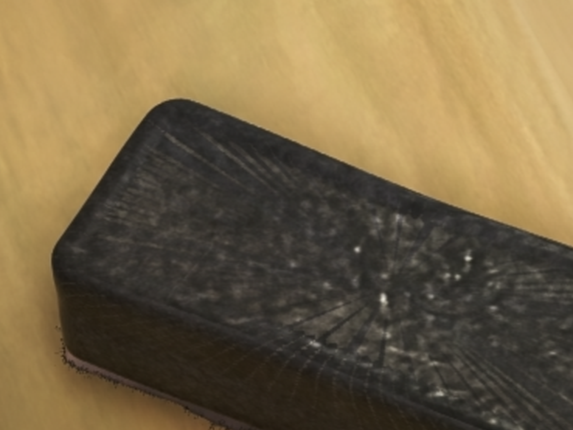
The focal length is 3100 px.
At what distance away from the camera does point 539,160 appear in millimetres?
629

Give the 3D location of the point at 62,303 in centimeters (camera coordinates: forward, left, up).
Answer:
(58.9, 4.3, -1.7)

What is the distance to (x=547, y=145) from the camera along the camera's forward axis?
63.2 cm

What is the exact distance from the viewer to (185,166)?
595mm

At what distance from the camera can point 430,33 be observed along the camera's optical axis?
653 mm

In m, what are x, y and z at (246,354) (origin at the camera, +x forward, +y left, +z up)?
(0.571, 0.007, -0.026)

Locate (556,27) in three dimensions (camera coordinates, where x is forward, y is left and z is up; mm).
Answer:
(652, -57, 39)

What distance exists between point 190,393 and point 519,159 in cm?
8.9

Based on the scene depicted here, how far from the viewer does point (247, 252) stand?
582 millimetres

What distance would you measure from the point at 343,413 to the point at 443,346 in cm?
2.2

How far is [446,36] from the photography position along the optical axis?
2.139ft

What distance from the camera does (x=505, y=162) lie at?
62.9 cm

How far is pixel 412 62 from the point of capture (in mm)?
648

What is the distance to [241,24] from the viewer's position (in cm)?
65.8
